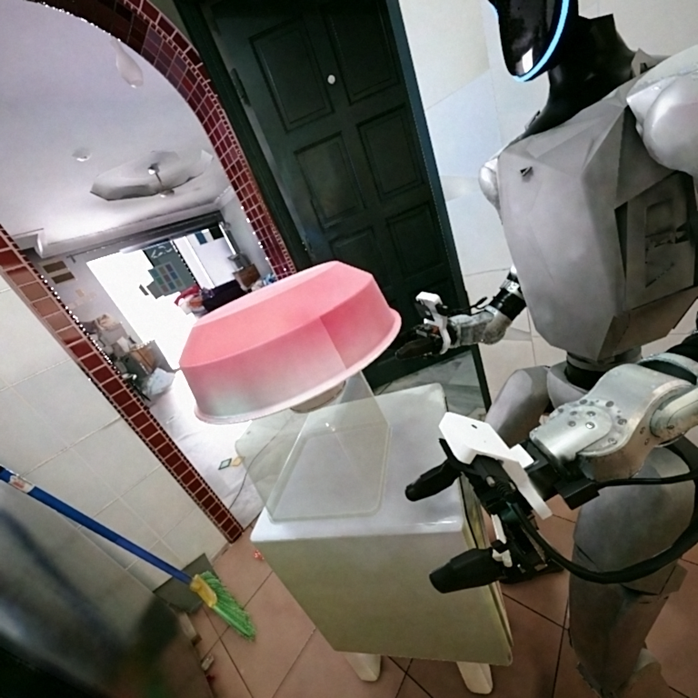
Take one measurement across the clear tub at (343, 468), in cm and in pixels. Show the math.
Real span ≈ 21.9 cm
Edges: (258, 494), (391, 432)
Span in pixels = sqrt((391 - 258)^2 + (494 - 432)^2) = 147 px
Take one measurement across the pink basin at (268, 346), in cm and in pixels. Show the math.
Real span ≈ 22.3 cm
Edges: (188, 387), (384, 300)
Span in pixels = sqrt((384 - 188)^2 + (387 - 300)^2) = 214 px
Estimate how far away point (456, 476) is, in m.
0.32
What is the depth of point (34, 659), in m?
0.46
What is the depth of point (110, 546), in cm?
104.6
